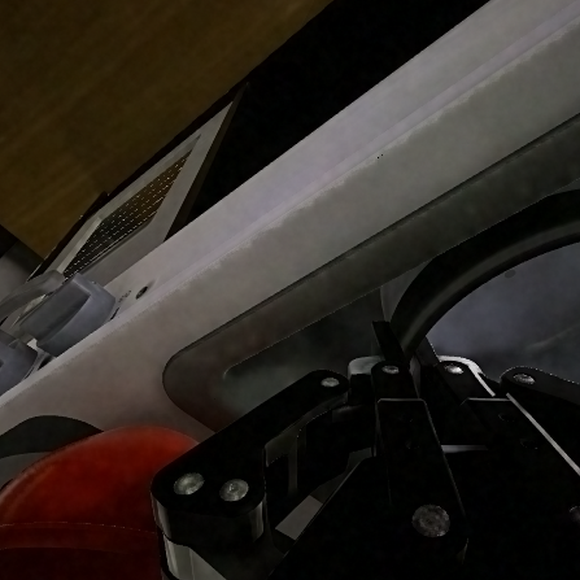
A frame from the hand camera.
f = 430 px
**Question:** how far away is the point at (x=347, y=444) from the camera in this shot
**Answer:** 11.8 cm

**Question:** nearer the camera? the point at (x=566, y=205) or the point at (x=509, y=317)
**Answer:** the point at (x=566, y=205)

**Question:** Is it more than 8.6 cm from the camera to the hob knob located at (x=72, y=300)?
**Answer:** yep

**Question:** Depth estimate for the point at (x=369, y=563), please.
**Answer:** 6.7 cm

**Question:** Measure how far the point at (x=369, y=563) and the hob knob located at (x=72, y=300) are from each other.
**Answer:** 18.3 cm

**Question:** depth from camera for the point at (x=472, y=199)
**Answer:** 10.1 cm

